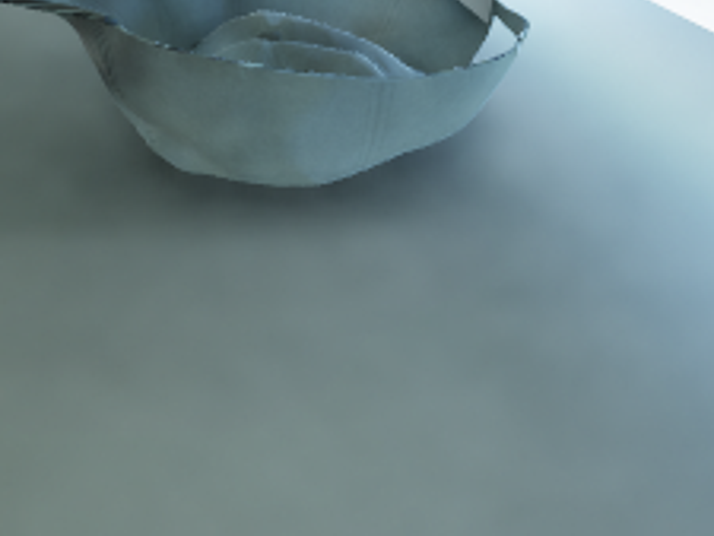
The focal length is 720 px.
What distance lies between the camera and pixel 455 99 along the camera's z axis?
28.3cm

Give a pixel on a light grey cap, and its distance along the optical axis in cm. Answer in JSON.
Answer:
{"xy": [188, 36], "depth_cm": 40.3}

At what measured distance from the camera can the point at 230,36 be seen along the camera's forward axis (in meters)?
0.361

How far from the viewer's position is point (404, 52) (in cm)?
39.3

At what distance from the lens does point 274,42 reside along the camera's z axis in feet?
1.117

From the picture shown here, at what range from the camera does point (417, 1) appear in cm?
38.6

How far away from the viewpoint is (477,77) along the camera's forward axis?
0.279 m

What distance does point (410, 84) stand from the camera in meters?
0.266

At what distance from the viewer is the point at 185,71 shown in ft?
0.845
